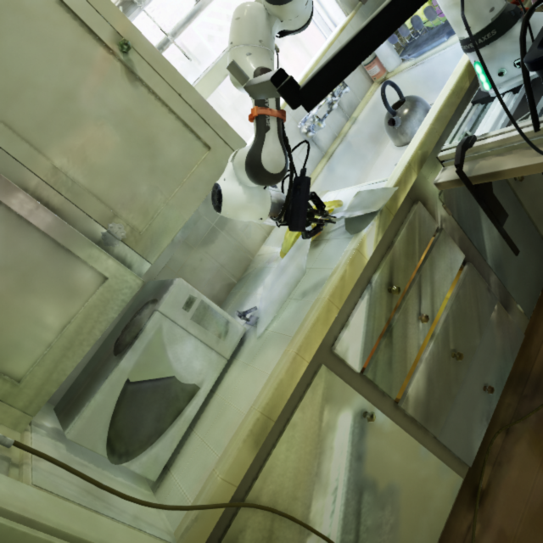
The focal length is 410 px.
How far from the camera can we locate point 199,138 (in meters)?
1.106

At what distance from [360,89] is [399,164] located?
0.783m

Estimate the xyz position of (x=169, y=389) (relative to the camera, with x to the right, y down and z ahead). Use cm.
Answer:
(-26.3, 30.5, 105.2)

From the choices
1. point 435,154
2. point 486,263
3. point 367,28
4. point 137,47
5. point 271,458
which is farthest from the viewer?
point 486,263

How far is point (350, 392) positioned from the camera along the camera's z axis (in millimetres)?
1068

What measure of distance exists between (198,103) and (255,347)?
2.227ft

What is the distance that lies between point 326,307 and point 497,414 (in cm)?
93.0

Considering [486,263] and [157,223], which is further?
[486,263]

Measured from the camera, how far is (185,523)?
86.5 cm

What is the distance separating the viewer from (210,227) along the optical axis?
1.456 meters

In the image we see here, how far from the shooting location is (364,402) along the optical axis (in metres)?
1.093

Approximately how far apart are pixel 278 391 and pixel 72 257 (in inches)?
21.84

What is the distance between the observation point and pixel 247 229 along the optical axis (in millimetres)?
1531

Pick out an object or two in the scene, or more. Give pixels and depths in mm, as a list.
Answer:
- steel kettle (411, 114): 1557 mm
- drawer (386, 294): 1117 mm
- grey cloth (355, 221): 1162 mm

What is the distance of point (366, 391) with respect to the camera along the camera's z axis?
1109mm

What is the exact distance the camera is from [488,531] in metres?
1.275

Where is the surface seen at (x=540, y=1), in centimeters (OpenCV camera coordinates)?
(54.1, -54.5, 82.3)

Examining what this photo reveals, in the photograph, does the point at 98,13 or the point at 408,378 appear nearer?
the point at 98,13
